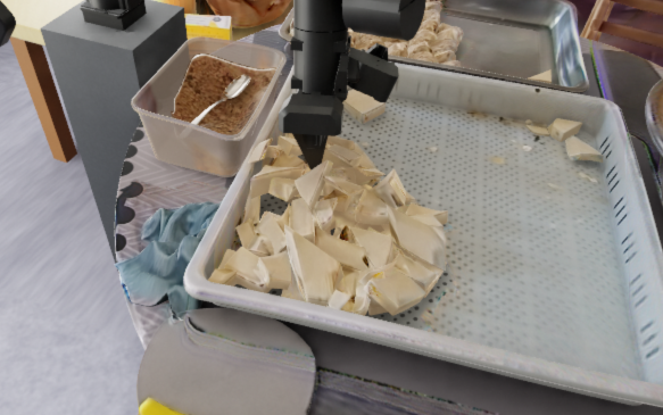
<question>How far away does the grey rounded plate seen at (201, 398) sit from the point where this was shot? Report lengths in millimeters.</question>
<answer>457 millimetres</answer>
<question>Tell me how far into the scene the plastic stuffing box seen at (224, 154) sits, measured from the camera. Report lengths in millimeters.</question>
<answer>625 millimetres</answer>
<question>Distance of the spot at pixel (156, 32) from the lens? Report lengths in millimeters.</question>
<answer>717 millimetres</answer>
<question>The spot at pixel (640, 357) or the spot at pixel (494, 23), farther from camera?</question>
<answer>the spot at pixel (494, 23)</answer>
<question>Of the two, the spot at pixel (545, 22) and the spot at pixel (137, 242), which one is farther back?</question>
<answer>the spot at pixel (545, 22)</answer>
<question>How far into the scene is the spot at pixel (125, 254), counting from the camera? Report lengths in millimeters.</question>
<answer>564 millimetres</answer>
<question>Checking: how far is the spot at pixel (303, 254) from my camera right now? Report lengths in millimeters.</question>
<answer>518 millimetres</answer>
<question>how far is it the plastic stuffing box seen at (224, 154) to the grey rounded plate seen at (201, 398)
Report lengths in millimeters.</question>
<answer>286 millimetres</answer>
